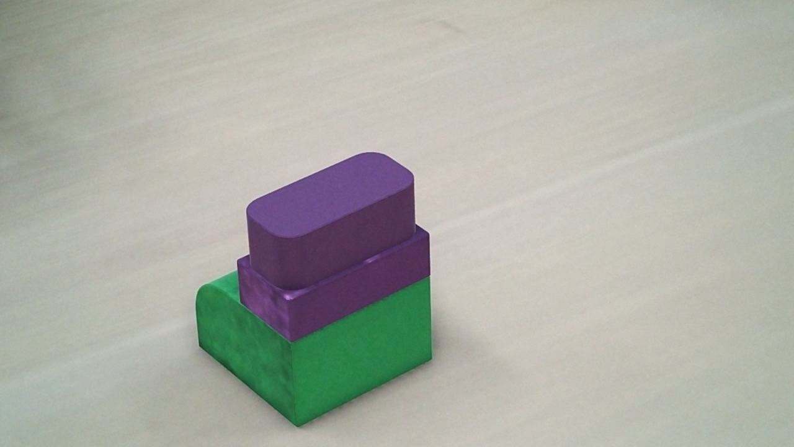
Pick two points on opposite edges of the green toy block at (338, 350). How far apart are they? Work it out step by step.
True size ≈ 8.7 cm
Edge pixels: (199, 345), (432, 354)
Apparent size = √((432 - 199)² + (354 - 345)²) = 233 px
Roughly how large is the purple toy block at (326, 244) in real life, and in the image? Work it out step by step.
True size ≈ 6.9 cm
Edge pixels: (238, 287), (414, 203)
Apparent size = √((414 - 238)² + (287 - 203)²) = 195 px
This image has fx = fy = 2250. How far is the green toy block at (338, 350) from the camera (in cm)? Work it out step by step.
Distance = focal length · true size / apparent size = 2250 · 8.7 / 233 = 84.0 cm
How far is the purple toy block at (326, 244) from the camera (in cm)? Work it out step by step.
Distance = focal length · true size / apparent size = 2250 · 6.9 / 195 = 79.6 cm
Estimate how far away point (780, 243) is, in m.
0.89
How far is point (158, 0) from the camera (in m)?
1.07
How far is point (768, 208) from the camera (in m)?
0.91
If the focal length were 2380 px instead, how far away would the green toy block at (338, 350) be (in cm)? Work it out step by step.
Distance = focal length · true size / apparent size = 2380 · 8.7 / 233 = 88.9 cm
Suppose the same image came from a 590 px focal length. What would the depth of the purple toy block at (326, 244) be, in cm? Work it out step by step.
Distance = focal length · true size / apparent size = 590 · 6.9 / 195 = 20.9 cm
